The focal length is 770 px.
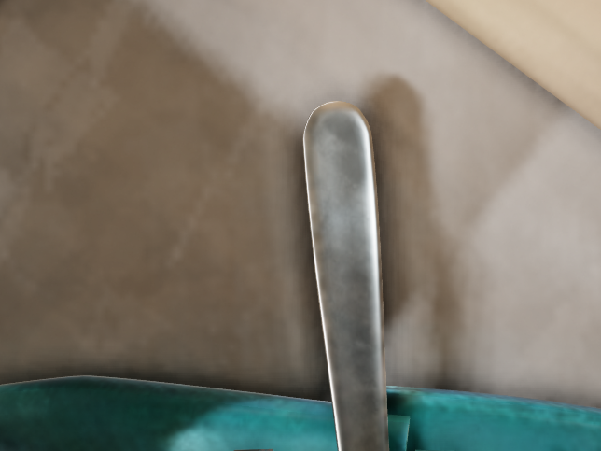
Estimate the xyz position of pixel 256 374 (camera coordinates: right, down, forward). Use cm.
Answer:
(-0.9, 3.1, 16.3)

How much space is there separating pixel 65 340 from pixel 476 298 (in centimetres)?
9.0

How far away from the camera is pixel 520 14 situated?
10.7 centimetres

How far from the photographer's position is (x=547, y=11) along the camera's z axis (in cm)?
9.5

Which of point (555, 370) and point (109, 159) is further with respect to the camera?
point (109, 159)

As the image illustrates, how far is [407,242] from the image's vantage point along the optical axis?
0.505ft

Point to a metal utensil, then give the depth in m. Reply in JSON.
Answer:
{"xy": [349, 197], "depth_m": 0.142}

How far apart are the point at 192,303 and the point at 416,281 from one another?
4.8 centimetres

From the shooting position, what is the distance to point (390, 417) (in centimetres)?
14.7

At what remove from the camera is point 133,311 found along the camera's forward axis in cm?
16.8

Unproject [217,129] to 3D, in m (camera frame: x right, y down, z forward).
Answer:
(-0.017, -0.020, 0.162)

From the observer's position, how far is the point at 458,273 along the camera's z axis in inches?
5.97

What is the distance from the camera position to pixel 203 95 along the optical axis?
0.533 feet

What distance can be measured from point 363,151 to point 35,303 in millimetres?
84

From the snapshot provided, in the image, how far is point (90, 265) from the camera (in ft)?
0.559
